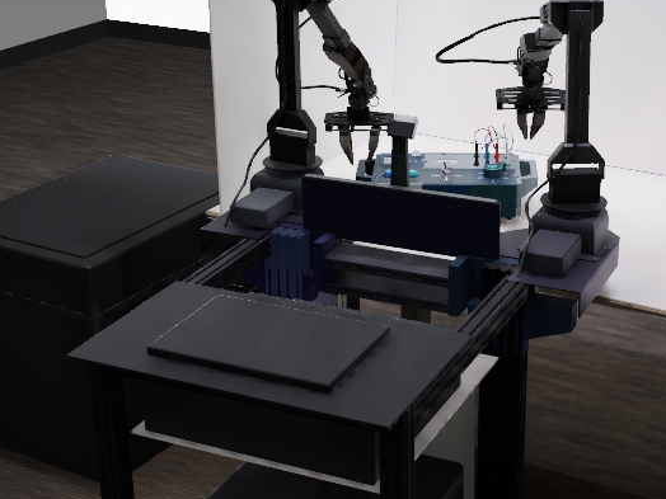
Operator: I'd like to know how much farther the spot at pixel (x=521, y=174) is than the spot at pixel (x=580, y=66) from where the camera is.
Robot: 0.61 meters
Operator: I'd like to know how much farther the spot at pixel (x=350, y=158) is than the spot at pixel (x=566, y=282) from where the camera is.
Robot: 0.67 meters
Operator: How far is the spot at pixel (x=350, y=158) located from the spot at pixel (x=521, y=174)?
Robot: 0.39 meters
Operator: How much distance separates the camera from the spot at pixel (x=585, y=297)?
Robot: 2.35 meters
